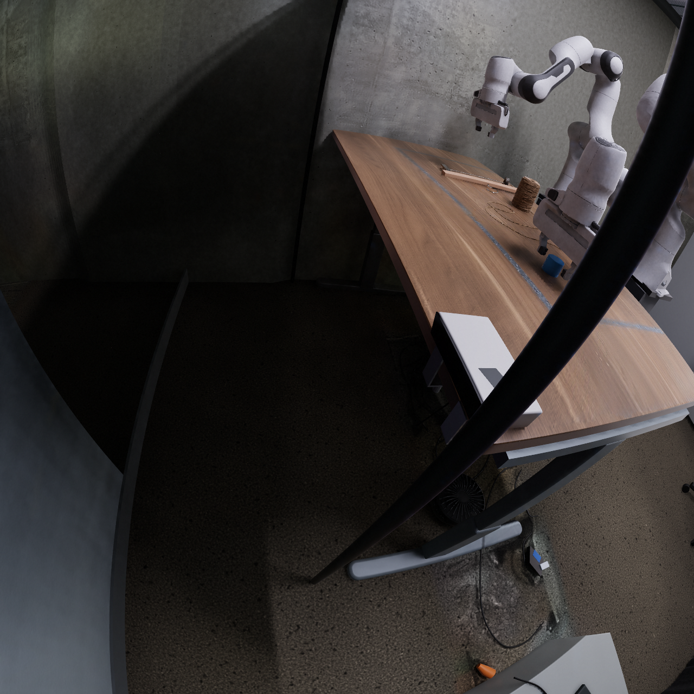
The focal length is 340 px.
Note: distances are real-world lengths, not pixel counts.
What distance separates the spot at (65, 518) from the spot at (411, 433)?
1197 millimetres
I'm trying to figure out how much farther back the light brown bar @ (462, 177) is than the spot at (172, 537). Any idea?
149 millimetres
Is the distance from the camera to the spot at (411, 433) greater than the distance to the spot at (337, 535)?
yes
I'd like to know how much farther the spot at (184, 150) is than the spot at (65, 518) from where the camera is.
694 millimetres
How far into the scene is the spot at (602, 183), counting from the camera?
443 millimetres
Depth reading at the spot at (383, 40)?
1013 millimetres
